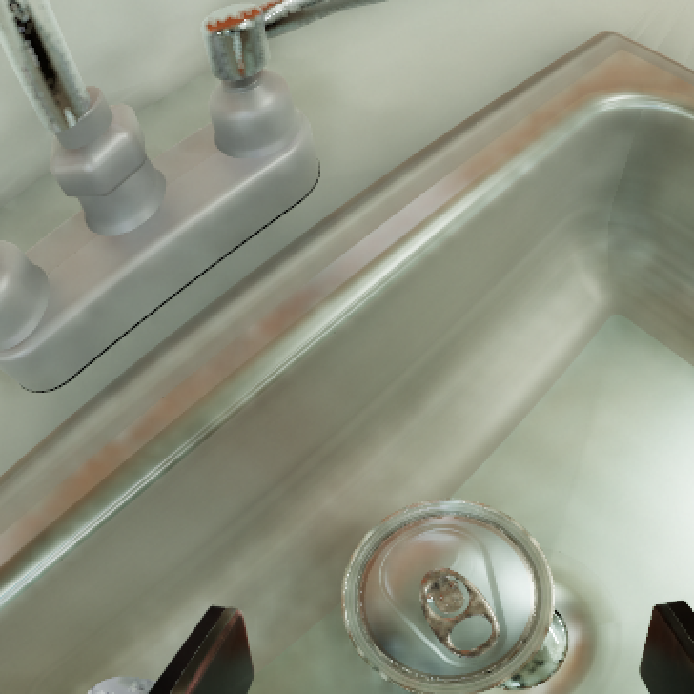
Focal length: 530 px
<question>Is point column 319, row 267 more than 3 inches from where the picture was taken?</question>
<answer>yes</answer>
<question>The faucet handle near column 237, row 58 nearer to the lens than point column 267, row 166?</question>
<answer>yes</answer>
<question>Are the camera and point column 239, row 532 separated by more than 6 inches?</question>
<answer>yes</answer>
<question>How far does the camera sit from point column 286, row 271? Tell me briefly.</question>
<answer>The camera sees point column 286, row 271 at a depth of 6.5 inches.</answer>
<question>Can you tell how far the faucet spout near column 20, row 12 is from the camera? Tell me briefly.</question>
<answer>Measured from the camera, the faucet spout near column 20, row 12 is 3.7 inches away.</answer>
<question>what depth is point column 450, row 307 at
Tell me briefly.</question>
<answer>Point column 450, row 307 is at a depth of 8.4 inches.</answer>
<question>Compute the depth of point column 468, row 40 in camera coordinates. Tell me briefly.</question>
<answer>Along the camera's viewing axis, point column 468, row 40 is 8.7 inches out.</answer>
